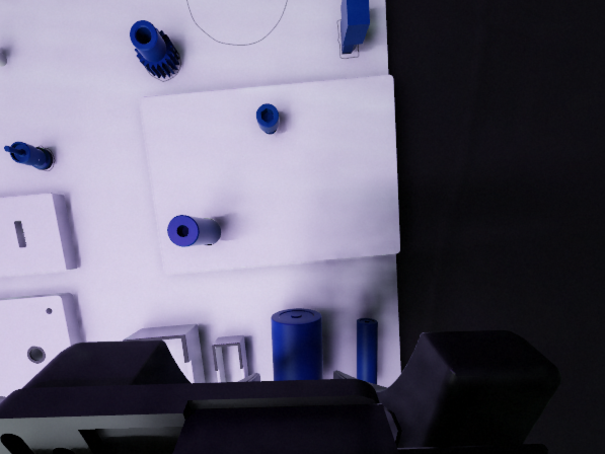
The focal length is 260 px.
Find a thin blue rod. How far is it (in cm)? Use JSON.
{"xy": [363, 324], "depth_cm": 17.0}
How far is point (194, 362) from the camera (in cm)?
17.2
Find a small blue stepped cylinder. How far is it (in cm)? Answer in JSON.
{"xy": [31, 154], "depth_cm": 15.6}
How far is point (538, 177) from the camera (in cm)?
17.8
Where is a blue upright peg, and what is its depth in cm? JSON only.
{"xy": [186, 228], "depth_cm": 13.1}
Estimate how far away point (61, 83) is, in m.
0.164
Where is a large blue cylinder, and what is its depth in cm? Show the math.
Pixel: (294, 351)
Opposite edges: (271, 345), (322, 343)
Apparent size = sqrt((322 - 271)^2 + (345 - 343)^2) = 51 px
True size: about 3.1 cm
Distance = focal length * true size / apparent size = 260 * 3.1 / 51 = 15.8 cm
